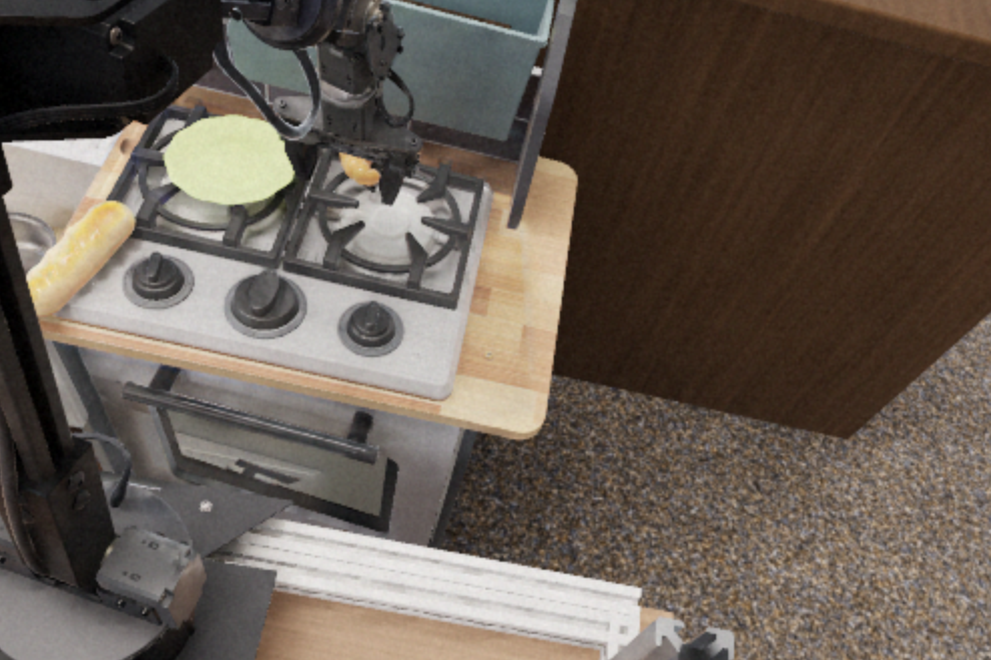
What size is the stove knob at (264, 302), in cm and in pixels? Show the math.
Actual size ≈ 4.6 cm
Opposite edges: (235, 317), (292, 289)
Size in pixels = √((292 - 235)² + (317 - 289)²) = 64 px
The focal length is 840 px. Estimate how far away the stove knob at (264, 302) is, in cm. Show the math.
Depth = focal length · actual size / size in pixels = 840 · 4.6 / 64 = 60.4 cm
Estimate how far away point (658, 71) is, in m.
0.83
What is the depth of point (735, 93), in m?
0.84
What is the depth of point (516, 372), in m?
0.65
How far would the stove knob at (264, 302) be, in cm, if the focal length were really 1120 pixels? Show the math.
Depth = focal length · actual size / size in pixels = 1120 · 4.6 / 64 = 80.5 cm
